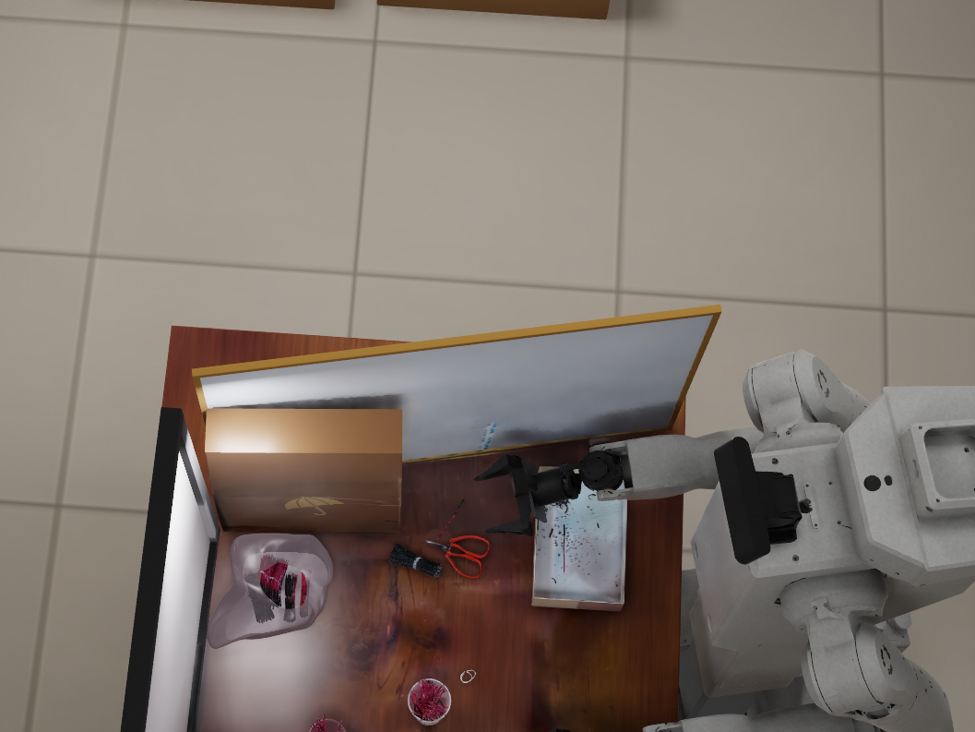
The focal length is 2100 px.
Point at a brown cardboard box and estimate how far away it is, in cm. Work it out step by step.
Position in the image: (361, 461)
Edges: (208, 470), (402, 471)
Size in pixels = √((402 - 208)² + (471 - 470)²) = 194 px
Real size ≈ 31.8 cm
Distance from the camera = focal length × real size / size in pixels = 2100 × 31.8 / 194 = 344.2 cm
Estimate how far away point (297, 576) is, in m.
3.735
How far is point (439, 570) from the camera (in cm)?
373.5
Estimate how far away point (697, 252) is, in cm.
479.5
